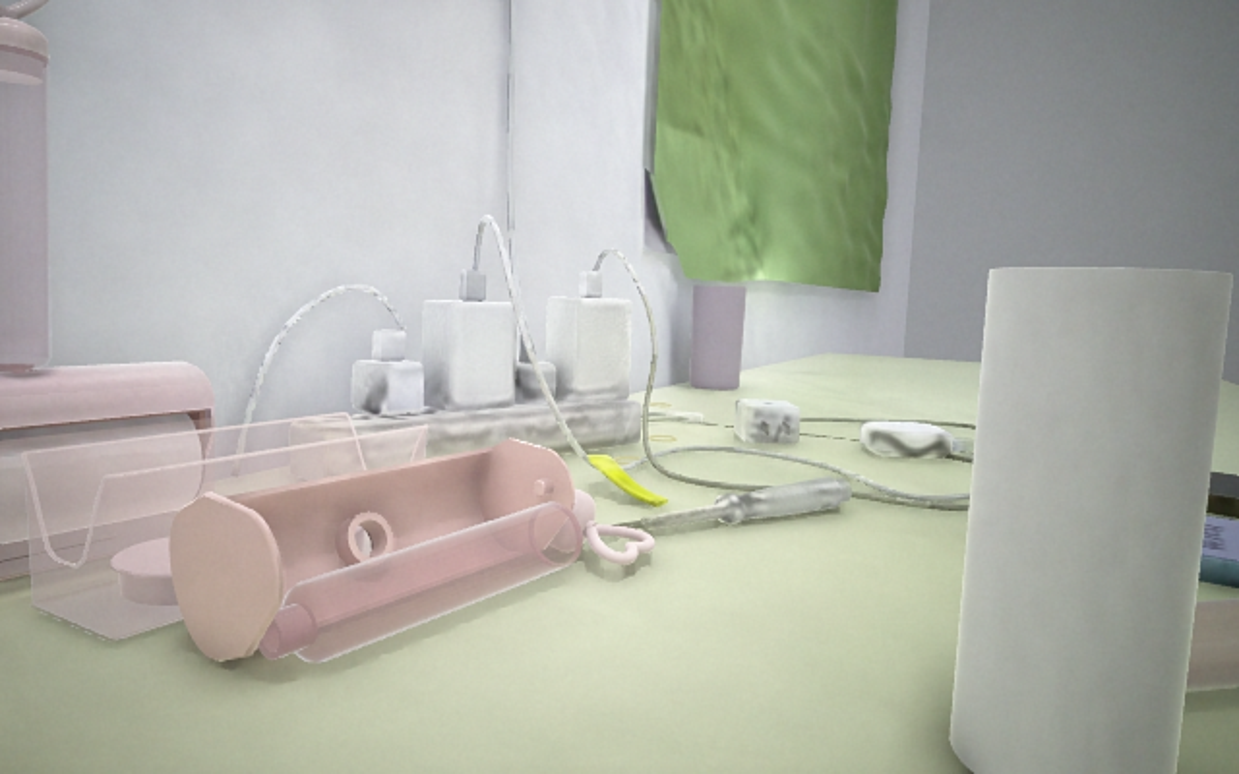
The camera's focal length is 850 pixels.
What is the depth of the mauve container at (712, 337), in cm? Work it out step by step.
Real span ≈ 5.2 cm
Edge pixels: (691, 336), (743, 339)
Apparent span = √((743 − 691)² + (339 − 336)²) = 52 px
Distance from the camera = focal length × real span / apparent span = 850 × 5.2 / 52 = 85.0 cm
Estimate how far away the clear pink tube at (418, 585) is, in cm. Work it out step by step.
Real span ≈ 2.0 cm
Edge pixels: (404, 549), (431, 619)
Apparent span = √((431 − 404)² + (619 − 549)²) = 75 px
Distance from the camera = focal length × real span / apparent span = 850 × 2.0 / 75 = 22.7 cm
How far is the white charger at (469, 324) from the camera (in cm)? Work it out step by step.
Real span ≈ 7.5 cm
Edge pixels: (469, 269), (469, 409)
Apparent span = 409 − 269 = 140 px
Distance from the camera = focal length × real span / apparent span = 850 × 7.5 / 140 = 45.5 cm
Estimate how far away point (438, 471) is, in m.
0.286
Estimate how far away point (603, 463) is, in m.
0.396
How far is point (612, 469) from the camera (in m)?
0.392
